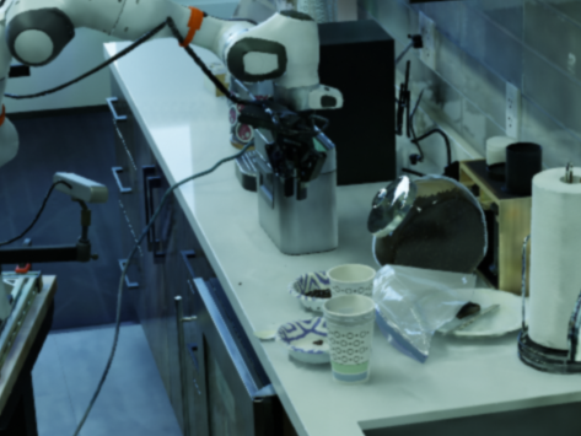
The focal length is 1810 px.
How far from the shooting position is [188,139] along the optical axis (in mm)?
4423

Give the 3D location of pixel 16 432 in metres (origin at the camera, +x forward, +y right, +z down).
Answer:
(3.588, -0.543, 0.426)

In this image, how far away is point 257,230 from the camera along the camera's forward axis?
379.7 centimetres

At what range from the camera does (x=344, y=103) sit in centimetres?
398.6

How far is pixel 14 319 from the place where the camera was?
3.542 meters

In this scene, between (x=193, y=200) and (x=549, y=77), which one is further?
(x=193, y=200)

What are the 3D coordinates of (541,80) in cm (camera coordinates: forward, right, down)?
(346.8, 48.1, -26.4)

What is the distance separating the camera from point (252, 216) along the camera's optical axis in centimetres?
387.8

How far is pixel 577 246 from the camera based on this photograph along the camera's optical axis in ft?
9.836

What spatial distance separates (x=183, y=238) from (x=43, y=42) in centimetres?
104.5

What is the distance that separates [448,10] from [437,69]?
0.589ft

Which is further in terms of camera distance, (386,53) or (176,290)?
(176,290)

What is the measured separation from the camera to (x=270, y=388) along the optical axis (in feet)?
10.388

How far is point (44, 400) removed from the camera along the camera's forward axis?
5.051 meters

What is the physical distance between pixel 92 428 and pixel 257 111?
1.763m

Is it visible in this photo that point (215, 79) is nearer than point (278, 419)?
No

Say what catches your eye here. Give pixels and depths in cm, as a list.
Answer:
- paper towel holder (536,349): 309.8 cm
- coffee bean jar (432,219): 339.8 cm
- clear plastic zip bag (404,288): 329.0 cm

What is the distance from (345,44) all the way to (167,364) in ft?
3.870
